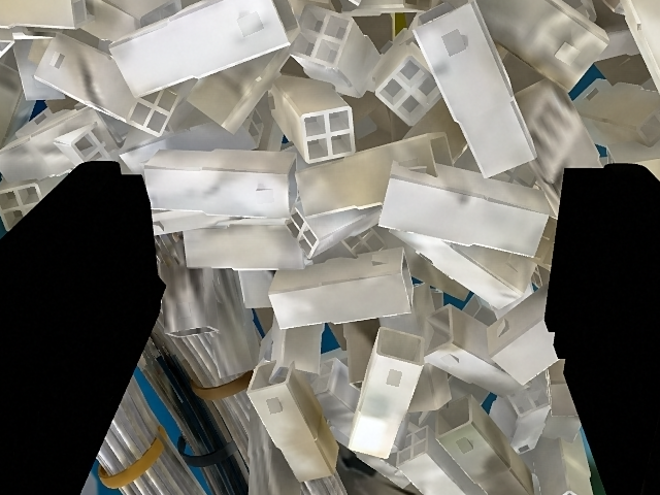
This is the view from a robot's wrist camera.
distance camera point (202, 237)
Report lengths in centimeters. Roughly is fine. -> 15 cm.
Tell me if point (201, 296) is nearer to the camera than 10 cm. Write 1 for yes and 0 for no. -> 0
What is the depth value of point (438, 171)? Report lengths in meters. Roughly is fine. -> 0.12 m.
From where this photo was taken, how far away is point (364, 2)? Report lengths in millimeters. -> 124 mm.
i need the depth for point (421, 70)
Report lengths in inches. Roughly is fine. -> 5 in.
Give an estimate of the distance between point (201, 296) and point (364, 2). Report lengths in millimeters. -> 71 mm.
